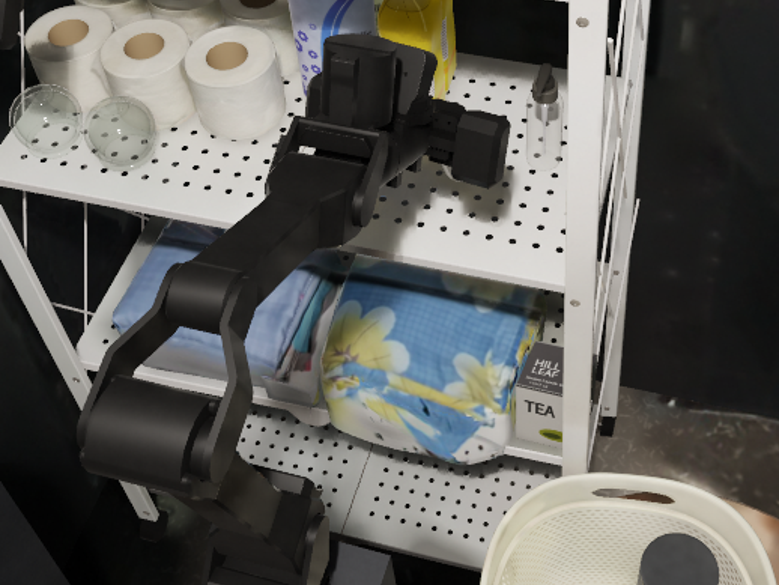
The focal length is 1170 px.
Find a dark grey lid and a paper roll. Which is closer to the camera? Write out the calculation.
Dark grey lid: at (672, 555), depth ≈ 116.3 cm
Paper roll: at (229, 69), depth ≈ 130.3 cm
Depths: 116.3 < 130.3
Closer to the camera: dark grey lid
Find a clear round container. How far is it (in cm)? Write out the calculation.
Position in the image: (121, 136)
Edges: (119, 96), (119, 171)
Span in pixels = 171 - 96 = 75 px
Physical span ≈ 8.6 cm
Depth = focal length · physical span / span in pixels = 1170 · 8.6 / 75 = 134.2 cm
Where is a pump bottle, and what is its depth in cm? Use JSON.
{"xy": [543, 112], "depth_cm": 123.5}
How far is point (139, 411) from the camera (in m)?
0.651
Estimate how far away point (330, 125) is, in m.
0.893
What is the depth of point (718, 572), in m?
1.151
